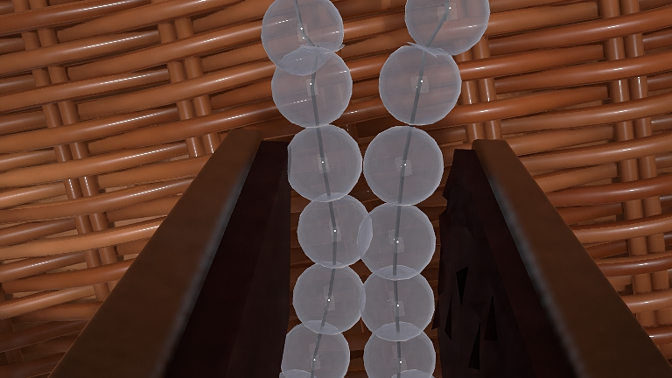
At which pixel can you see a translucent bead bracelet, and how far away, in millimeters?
[394, 167], 67 millimeters

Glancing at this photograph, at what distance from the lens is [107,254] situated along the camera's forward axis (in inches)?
4.51

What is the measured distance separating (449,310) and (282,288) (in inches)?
0.64

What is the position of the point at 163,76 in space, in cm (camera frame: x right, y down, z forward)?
(-2.6, -1.7, 10.9)

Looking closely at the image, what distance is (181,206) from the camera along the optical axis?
0.056 meters

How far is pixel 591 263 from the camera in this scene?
1.96 inches

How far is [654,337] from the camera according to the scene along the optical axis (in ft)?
0.352

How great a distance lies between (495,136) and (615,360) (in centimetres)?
6.8

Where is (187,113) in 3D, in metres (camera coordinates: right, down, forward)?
(-0.022, -0.011, 0.108)

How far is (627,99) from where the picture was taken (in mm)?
102

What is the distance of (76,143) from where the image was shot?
0.111 m

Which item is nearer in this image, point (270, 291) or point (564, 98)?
point (270, 291)

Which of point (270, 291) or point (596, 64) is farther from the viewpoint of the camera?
point (596, 64)

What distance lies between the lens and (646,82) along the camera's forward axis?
10.2 cm

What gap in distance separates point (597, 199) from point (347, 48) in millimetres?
42

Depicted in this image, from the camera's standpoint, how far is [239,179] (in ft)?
0.204

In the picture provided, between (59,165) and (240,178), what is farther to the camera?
(59,165)

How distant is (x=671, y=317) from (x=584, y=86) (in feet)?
0.123
